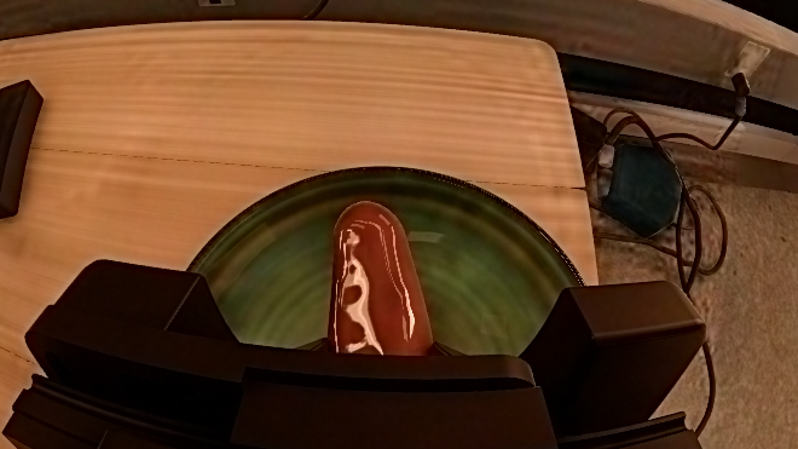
| lateral move to align with the black flat block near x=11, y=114 (cm) | 30 to the left |
| the black flat block ahead of fingertips along the approach axis (cm) | 13 |
